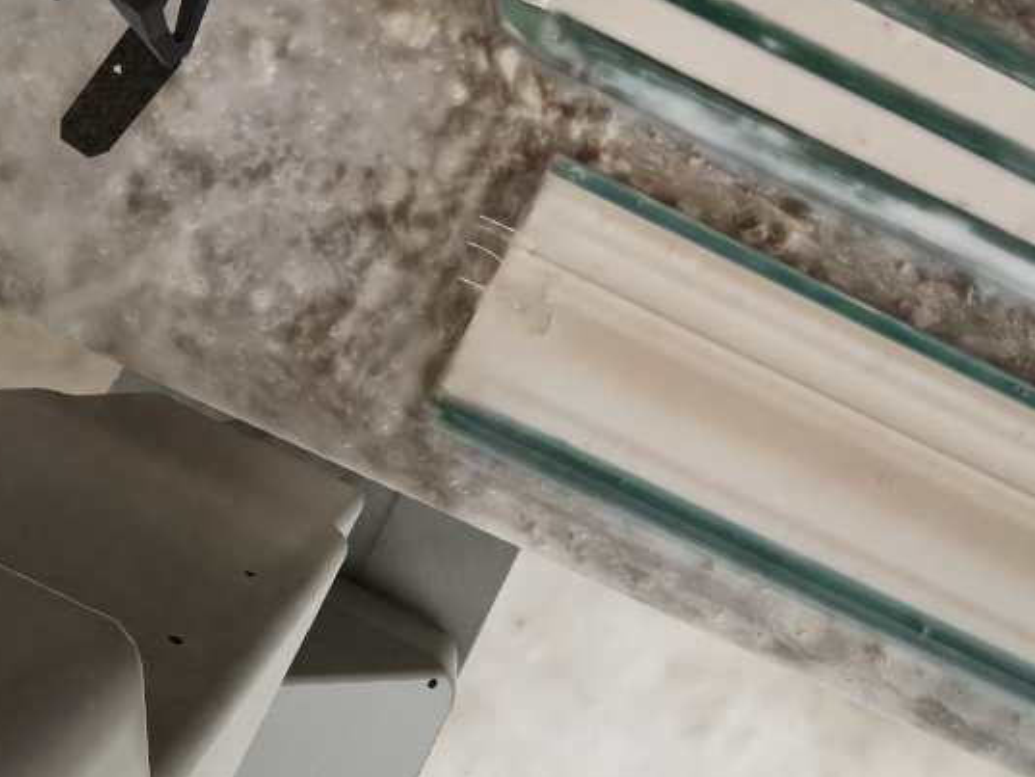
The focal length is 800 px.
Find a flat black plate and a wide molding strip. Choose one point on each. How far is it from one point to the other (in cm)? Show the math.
Flat black plate: at (83, 130), depth ≈ 40.3 cm
Wide molding strip: at (852, 481), depth ≈ 41.8 cm
Gap across the image ≈ 43.0 cm
Depth gap = 41.8 - 40.3 = 1.5 cm
Distance = sqrt(gap across the image^2 + depth gap^2) = sqrt(43.0^2 + 1.5^2) = 43.0 cm
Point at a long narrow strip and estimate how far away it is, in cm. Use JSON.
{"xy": [966, 157], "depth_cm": 43.4}
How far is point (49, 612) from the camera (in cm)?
8.8
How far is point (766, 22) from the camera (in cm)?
43.2
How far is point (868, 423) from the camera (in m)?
0.421
